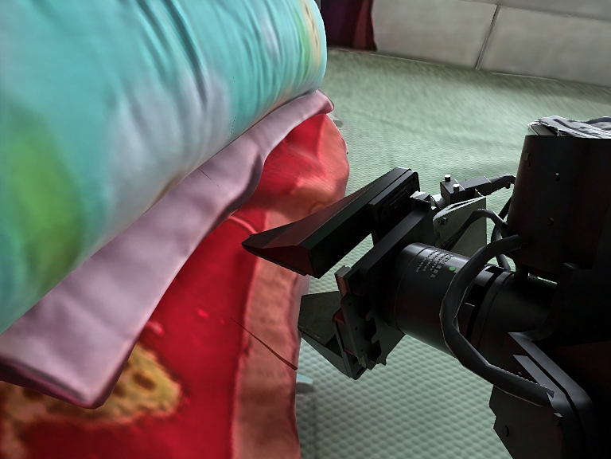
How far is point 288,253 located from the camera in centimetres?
24.8

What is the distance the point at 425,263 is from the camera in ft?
0.78

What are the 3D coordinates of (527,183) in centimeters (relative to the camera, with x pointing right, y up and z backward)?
(10.2, 2.1, -18.9)

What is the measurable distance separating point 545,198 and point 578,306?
0.05 meters

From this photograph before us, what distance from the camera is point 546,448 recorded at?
0.13 meters

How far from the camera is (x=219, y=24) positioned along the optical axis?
20.3cm

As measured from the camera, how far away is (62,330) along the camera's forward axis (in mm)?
177

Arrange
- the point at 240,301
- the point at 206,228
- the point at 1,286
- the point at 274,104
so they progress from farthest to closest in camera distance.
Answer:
the point at 274,104 → the point at 240,301 → the point at 206,228 → the point at 1,286

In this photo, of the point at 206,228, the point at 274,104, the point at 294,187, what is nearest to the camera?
the point at 206,228

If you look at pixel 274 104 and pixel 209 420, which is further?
pixel 274 104

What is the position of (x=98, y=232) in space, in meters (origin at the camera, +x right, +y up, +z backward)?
(-0.072, -0.001, -0.143)

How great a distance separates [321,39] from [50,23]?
32.7 cm

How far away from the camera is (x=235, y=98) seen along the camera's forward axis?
218 mm

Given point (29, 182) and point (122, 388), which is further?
point (122, 388)

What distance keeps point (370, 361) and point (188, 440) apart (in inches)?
4.72

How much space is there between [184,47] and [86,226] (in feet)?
0.29

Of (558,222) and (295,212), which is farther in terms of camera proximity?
(295,212)

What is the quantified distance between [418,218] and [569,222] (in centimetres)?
9.5

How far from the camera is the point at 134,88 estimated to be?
14.6cm

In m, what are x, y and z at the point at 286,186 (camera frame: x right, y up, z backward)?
(-0.016, 0.038, -0.364)

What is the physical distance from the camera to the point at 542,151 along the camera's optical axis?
0.18 metres

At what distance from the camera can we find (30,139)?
109 millimetres

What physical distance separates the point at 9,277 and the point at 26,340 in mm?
74
